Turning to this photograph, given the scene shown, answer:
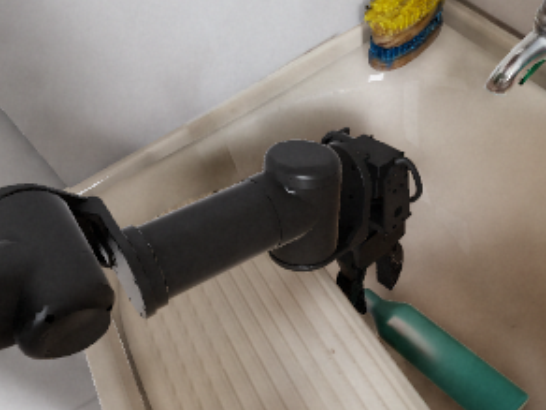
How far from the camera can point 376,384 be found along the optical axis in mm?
530

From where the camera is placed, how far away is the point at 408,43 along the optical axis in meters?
0.674

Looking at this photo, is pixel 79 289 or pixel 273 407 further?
pixel 273 407

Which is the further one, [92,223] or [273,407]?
[273,407]

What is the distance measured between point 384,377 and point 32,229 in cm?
37.7

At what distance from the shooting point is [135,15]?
55.8cm

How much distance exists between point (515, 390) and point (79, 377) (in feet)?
2.556

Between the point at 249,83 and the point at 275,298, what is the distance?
294 millimetres

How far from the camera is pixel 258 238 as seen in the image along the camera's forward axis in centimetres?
46.2

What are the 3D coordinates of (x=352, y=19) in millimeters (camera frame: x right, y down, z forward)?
(104, -249, 714)

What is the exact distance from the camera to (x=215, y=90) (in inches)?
26.69

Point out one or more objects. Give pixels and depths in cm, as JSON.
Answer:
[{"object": "blue bristled brush", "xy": [419, 42], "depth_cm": 68.9}, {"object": "green bottle", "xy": [481, 399], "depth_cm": 61.4}]

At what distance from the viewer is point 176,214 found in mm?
446

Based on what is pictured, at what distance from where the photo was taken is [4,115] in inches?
22.14

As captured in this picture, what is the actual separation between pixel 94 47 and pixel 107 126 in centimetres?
10.5

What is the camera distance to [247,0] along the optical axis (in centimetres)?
61.5

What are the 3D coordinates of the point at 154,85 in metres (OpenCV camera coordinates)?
(-0.148, -0.147, 0.626)

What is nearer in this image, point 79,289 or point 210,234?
point 79,289
